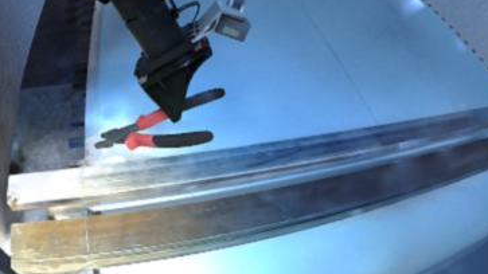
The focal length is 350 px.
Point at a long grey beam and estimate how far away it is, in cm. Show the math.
Position in the image: (265, 155)
Endpoints: (274, 141), (279, 174)
Apparent span = sqrt((279 - 274)^2 + (174 - 141)^2) = 33 px
Real span: about 6.2 cm
Depth = focal length * real span / apparent span = 350 * 6.2 / 33 = 65.8 cm
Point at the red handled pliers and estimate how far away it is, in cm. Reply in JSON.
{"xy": [124, 132], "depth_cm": 45.9}
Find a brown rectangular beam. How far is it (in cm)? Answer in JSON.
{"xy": [53, 239], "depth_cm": 42.6}
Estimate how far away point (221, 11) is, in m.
0.396
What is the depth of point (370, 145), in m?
0.685
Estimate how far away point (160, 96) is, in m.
0.454
